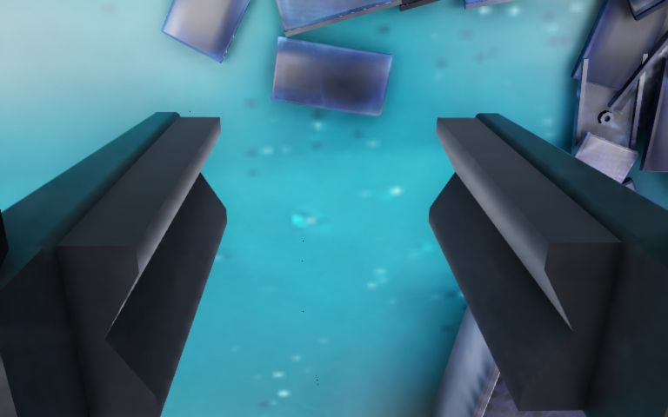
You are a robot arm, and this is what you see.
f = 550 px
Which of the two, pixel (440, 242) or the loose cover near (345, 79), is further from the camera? loose cover near (345, 79)
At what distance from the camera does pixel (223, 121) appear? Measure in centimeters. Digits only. 14.0
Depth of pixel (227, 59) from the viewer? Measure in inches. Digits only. 5.3
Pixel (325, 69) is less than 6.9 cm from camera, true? Nope.
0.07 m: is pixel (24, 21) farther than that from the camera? Yep.
